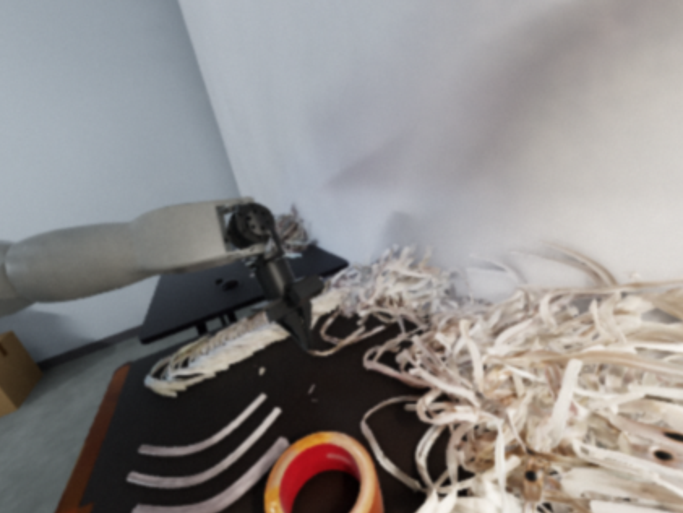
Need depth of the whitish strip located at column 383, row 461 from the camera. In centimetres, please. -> 29.5cm
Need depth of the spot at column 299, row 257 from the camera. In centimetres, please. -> 102.9cm
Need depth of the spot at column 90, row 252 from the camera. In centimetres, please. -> 37.6cm
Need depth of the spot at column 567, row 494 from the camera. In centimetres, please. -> 19.0cm
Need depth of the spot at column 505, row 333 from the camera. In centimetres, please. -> 31.7cm
